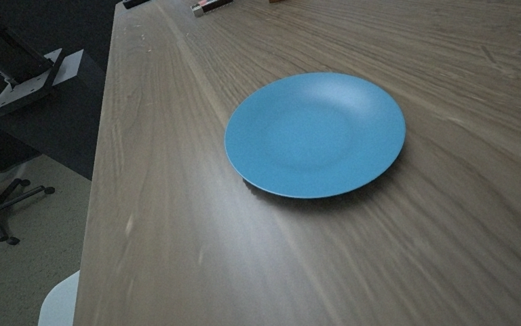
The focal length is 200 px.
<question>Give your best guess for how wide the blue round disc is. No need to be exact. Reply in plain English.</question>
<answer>Looks like 9 centimetres.</answer>
